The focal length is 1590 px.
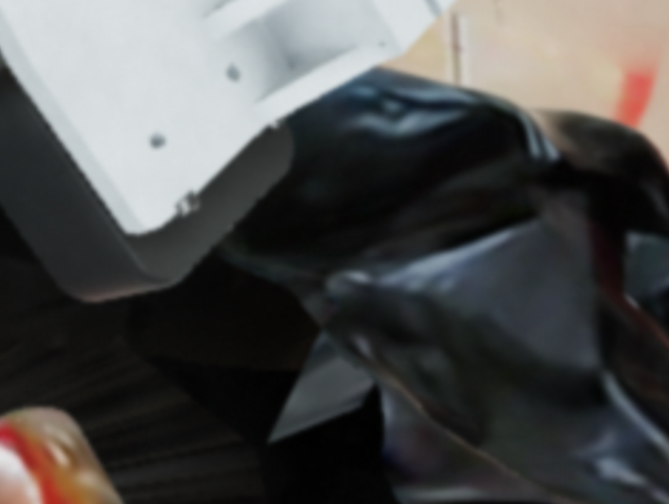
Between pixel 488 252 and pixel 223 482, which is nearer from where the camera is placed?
pixel 488 252

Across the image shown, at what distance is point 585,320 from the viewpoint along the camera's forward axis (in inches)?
15.82

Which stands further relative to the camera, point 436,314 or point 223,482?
point 223,482

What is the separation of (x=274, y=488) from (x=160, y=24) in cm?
25.9

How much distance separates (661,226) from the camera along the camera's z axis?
1.424 ft

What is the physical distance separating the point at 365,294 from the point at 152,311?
4.77 inches

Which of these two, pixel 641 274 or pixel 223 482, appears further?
pixel 223 482

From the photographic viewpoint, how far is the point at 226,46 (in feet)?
0.821

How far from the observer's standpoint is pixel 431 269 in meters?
0.402

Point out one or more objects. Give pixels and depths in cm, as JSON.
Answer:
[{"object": "cup", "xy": [35, 494], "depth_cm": 40.9}]

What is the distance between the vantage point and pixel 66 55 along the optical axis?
0.229 m

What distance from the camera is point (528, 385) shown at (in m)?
0.394

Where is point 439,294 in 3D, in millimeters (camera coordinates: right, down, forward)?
(26, 11, 398)

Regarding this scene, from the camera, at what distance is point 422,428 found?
34.9 cm

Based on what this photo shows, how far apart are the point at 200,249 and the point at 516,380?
0.161m

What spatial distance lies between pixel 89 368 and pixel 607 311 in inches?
6.53

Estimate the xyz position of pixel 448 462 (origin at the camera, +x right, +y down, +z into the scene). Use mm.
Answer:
(24, 45, 340)

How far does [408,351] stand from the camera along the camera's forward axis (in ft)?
1.277
